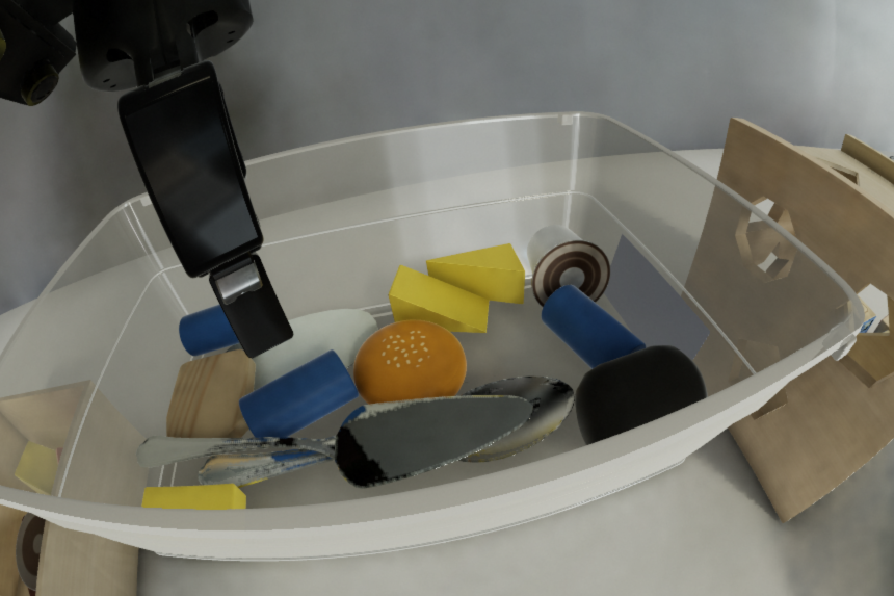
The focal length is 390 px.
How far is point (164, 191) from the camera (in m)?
0.078
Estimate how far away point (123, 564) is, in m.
0.104
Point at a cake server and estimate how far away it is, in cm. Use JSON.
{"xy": [421, 441], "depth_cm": 16.0}
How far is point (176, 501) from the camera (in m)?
0.129
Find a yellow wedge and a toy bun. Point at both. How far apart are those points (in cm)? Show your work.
Yellow wedge: pixel (426, 295), depth ≈ 23.2 cm
Toy bun: pixel (411, 373), depth ≈ 18.8 cm
Difference in the image plane ≈ 3.8 cm
Depth difference = 23.2 − 18.8 = 4.4 cm
Distance = √(difference in the image plane² + depth difference²) = √(3.8² + 4.4²) = 5.8 cm
